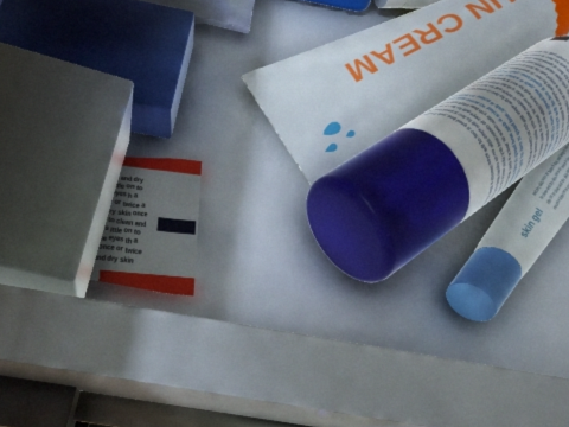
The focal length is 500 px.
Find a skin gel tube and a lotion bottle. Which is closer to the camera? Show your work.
Skin gel tube: pixel (552, 182), depth ≈ 19.0 cm
Lotion bottle: pixel (531, 123), depth ≈ 16.2 cm
Comparison: 16.2 < 19.0
Answer: lotion bottle
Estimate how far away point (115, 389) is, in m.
0.12
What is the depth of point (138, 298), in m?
0.16
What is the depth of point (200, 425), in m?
0.12
